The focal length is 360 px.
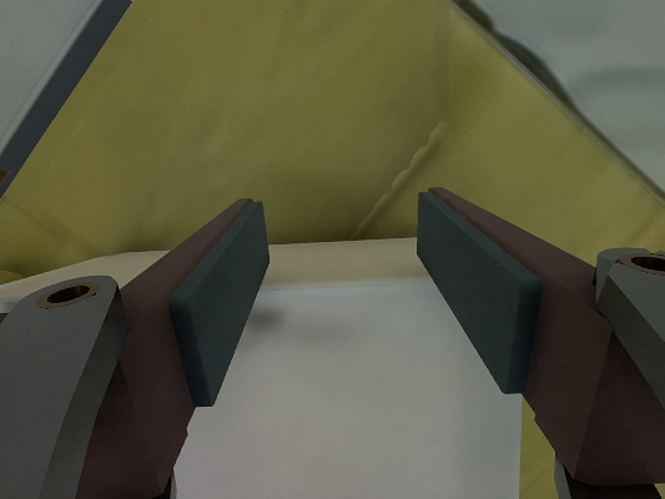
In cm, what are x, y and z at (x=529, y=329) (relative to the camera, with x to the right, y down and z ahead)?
(2.8, 1.1, 5.1)

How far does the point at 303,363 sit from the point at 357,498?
0.044 m

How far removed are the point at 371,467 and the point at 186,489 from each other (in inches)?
2.14

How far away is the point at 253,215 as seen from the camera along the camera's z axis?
92 mm

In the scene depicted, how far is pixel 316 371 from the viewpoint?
9.8cm

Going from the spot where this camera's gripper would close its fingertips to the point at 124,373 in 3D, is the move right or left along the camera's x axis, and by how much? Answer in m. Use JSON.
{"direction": "left", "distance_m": 0.025}

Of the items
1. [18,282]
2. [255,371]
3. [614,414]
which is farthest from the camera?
[18,282]

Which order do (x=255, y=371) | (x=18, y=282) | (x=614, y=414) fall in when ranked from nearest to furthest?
(x=614, y=414), (x=255, y=371), (x=18, y=282)

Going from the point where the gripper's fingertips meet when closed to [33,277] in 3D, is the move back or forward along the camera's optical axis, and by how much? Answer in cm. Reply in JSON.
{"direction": "forward", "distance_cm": 2.0}

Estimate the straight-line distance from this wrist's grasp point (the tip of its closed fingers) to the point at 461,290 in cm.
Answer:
4.6

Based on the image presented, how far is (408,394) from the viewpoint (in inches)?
3.90

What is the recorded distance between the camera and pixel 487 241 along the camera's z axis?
6.4 centimetres

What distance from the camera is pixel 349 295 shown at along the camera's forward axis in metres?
0.095

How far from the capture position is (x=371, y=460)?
0.103 meters

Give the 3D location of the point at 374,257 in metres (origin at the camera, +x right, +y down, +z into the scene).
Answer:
(0.015, 0.003, 0.132)

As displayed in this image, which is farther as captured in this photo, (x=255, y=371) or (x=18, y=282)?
(x=18, y=282)

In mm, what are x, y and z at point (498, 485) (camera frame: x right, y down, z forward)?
(47, 68, 103)

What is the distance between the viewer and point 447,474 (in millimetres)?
103

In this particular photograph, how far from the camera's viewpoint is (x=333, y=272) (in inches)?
4.37

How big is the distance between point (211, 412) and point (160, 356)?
0.210 ft

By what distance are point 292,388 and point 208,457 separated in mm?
33

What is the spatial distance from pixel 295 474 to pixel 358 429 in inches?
0.92

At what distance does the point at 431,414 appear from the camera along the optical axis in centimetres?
10.0

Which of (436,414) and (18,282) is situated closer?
(436,414)

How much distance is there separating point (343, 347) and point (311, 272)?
0.027 m

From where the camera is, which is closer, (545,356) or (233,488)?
(545,356)

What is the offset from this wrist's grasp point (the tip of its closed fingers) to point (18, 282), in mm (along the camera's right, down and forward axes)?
(-110, 18, 13)
